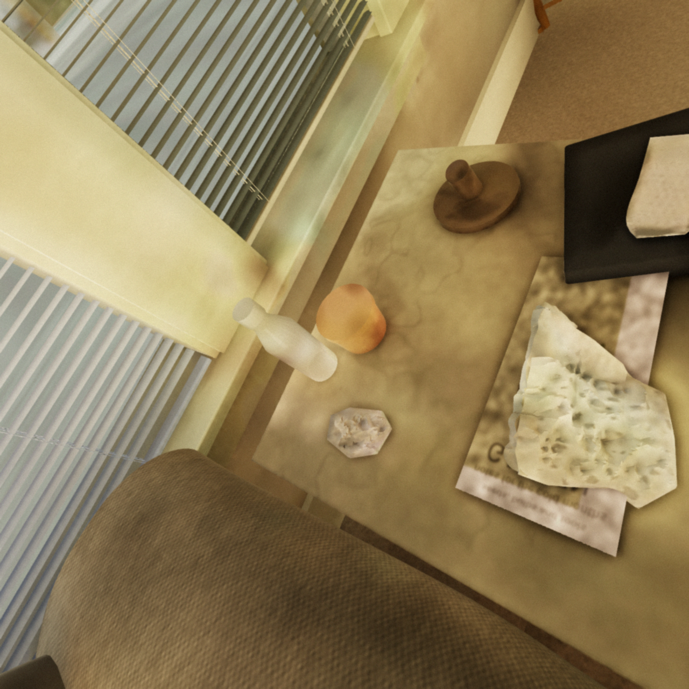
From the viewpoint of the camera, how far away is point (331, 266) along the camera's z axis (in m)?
0.82

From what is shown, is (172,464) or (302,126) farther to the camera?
(302,126)

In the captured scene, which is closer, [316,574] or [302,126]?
[316,574]

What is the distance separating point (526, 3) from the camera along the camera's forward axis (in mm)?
1290

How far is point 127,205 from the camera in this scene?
48.0cm

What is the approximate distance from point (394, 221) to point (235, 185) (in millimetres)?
265

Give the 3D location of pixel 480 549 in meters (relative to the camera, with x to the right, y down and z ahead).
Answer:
(0.111, 0.168, 0.323)

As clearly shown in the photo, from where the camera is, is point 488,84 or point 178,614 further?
point 488,84

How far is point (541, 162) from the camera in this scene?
1.494 feet

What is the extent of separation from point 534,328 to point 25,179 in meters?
0.51

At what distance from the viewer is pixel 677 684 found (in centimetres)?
24.2

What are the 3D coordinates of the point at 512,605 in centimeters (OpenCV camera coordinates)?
(12.6, 19.6, 29.8)

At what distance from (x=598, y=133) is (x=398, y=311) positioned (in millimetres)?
1091

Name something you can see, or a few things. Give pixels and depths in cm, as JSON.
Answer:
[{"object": "off-white bottle", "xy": [299, 353], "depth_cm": 42.2}, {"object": "brown stand", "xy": [458, 204], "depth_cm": 46.5}, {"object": "orange container", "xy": [356, 312], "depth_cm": 43.1}, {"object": "crumpled off-white sheet", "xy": [581, 414], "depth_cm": 30.0}]

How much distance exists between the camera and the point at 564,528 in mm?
294

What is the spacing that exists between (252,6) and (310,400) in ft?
1.93

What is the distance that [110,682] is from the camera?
307 mm

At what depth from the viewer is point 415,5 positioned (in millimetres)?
798
